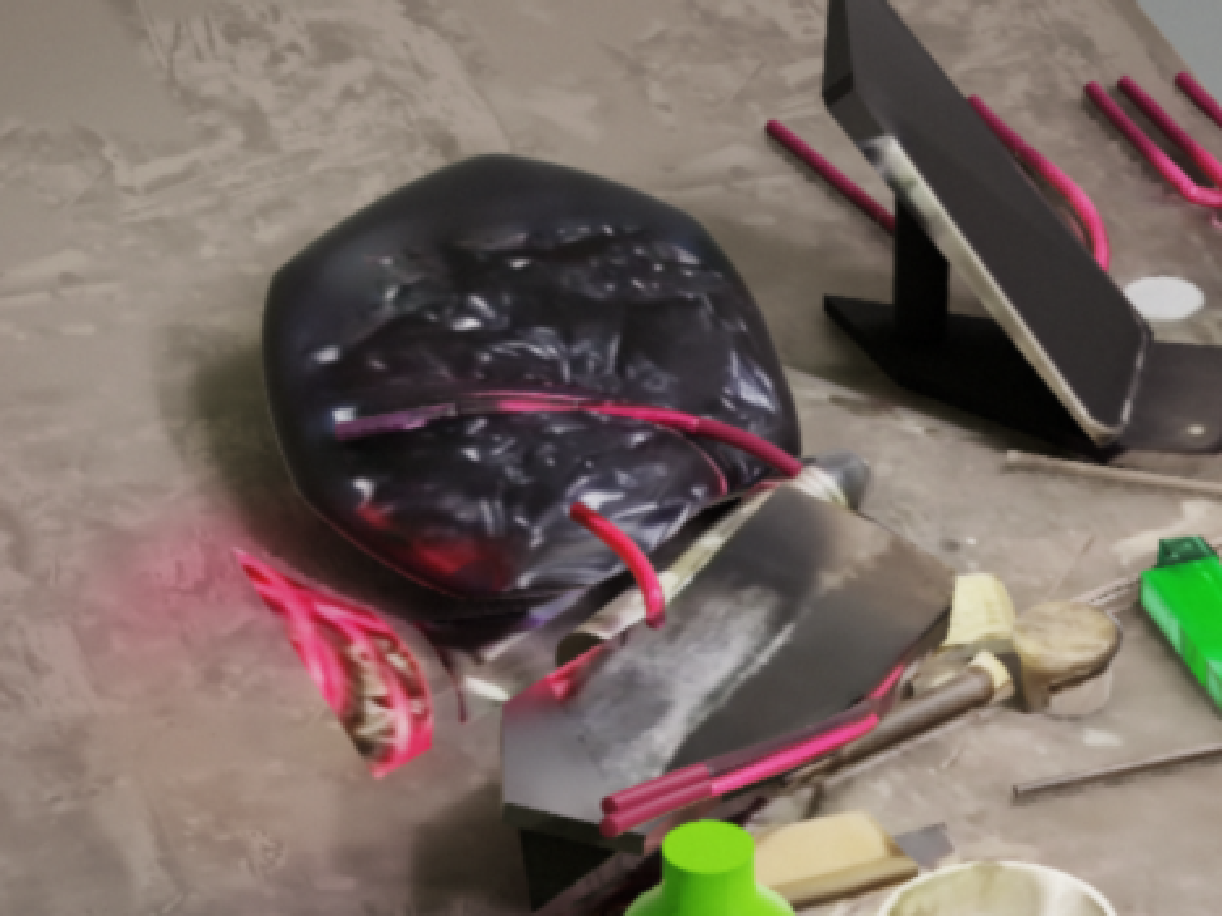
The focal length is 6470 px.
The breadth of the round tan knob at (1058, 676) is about 3 centimetres.
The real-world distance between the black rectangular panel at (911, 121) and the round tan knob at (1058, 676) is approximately 20 centimetres.
